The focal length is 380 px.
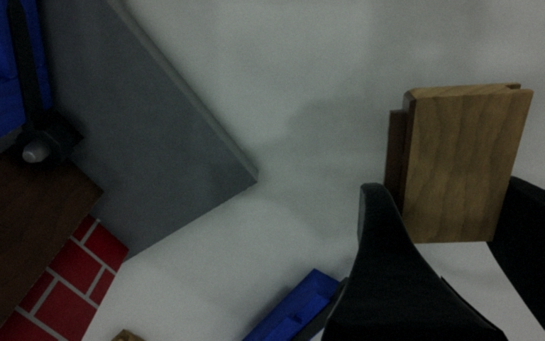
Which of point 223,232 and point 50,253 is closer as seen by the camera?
point 50,253

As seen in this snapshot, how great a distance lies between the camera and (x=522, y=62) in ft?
0.42

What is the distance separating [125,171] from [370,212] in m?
0.09

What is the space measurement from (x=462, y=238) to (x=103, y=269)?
0.413 feet

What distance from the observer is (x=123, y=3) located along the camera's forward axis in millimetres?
121

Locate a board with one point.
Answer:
(458, 163)

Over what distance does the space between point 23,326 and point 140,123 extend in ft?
0.23

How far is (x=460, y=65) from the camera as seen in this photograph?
5.06 inches

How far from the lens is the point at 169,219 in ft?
0.49

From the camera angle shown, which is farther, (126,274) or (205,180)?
(126,274)

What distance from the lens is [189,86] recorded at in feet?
0.44

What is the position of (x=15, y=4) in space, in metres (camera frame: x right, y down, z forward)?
(-0.068, -0.044, 0.099)

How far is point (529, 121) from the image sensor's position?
13.8 centimetres

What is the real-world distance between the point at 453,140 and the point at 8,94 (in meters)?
0.12

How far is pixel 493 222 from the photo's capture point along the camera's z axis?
0.11 meters

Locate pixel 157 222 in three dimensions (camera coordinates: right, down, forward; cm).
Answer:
(-4.6, 2.1, 15.2)

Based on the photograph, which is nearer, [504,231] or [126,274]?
[504,231]

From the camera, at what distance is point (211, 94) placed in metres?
0.14
